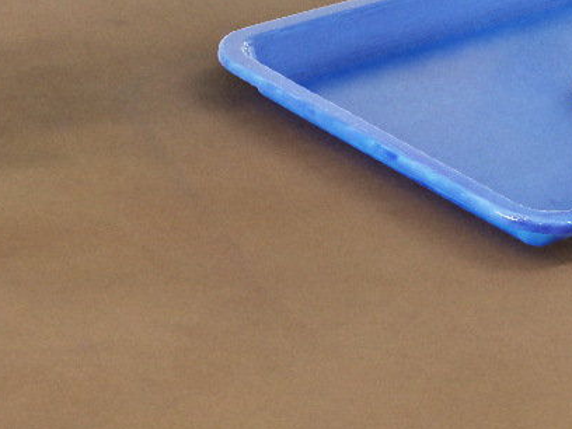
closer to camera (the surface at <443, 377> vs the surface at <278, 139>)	The surface at <443, 377>.
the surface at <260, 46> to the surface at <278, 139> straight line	0.076 metres.
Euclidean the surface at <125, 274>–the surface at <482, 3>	0.385 metres.
